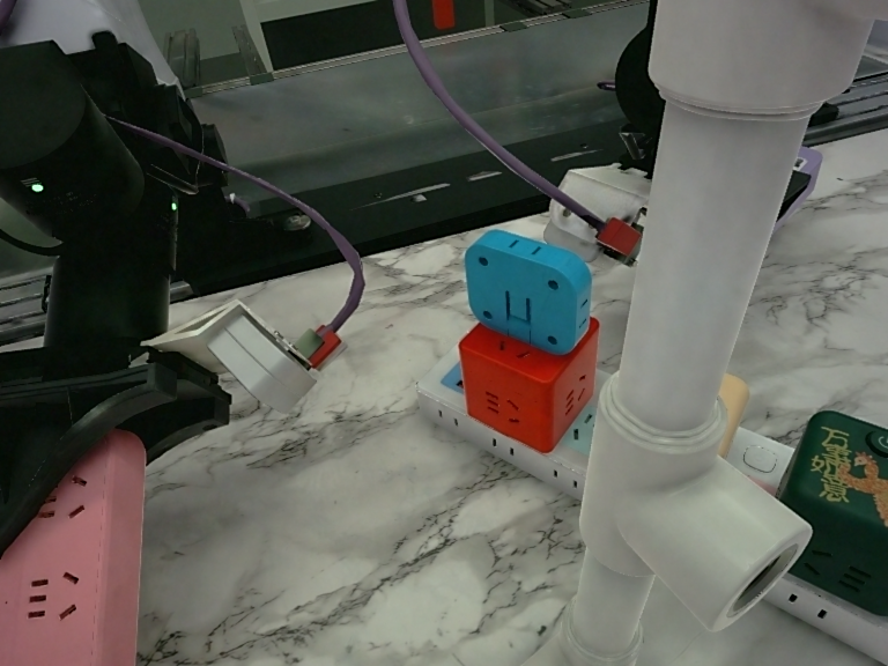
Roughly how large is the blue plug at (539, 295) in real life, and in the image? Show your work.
Real size: about 6.7 cm
Opposite edges: (466, 273), (589, 310)
Apparent size = sqrt((589 - 466)^2 + (310 - 273)^2) = 128 px
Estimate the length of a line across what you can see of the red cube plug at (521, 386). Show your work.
Real size: about 7.9 cm
Opposite edges: (463, 389), (595, 383)
Apparent size = sqrt((595 - 463)^2 + (389 - 383)^2) = 132 px
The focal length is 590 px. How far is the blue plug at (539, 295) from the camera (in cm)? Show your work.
Distance = focal length * real size / apparent size = 590 * 6.7 / 128 = 30.9 cm
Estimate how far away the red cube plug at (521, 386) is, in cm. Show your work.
Distance = focal length * real size / apparent size = 590 * 7.9 / 132 = 35.3 cm
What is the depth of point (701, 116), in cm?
10.4
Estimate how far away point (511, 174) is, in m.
0.645
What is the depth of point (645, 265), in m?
0.131
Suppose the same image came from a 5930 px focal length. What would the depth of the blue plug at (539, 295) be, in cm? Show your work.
Distance = focal length * real size / apparent size = 5930 * 6.7 / 128 = 310.4 cm
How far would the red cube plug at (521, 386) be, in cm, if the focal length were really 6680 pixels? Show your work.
Distance = focal length * real size / apparent size = 6680 * 7.9 / 132 = 399.8 cm
